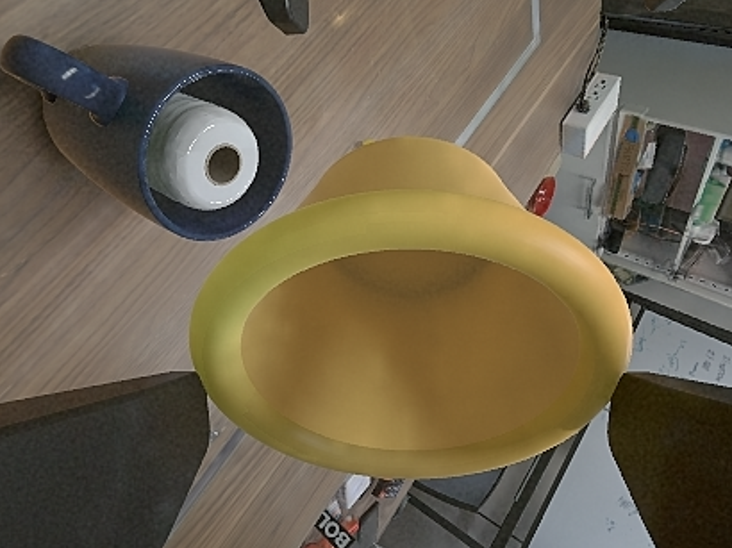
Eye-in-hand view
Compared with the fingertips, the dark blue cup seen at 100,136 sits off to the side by 13cm left.
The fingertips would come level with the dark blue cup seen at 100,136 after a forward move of 17cm.
